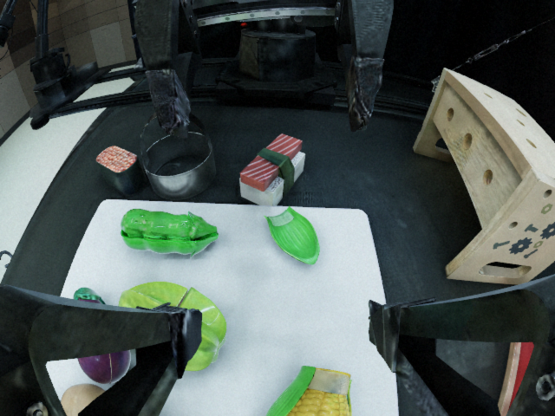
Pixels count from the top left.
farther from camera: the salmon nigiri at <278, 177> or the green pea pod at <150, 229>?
It would be the salmon nigiri.
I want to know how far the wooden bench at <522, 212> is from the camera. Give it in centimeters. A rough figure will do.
Close to 11 cm.
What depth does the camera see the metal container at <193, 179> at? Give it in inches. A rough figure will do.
9 in or so.
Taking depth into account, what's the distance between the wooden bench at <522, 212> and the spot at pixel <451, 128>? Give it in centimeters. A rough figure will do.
14 cm or so.
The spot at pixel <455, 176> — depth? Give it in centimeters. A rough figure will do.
Depth: 29 cm.
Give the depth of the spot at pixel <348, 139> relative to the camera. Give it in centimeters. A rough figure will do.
Roughly 32 cm.
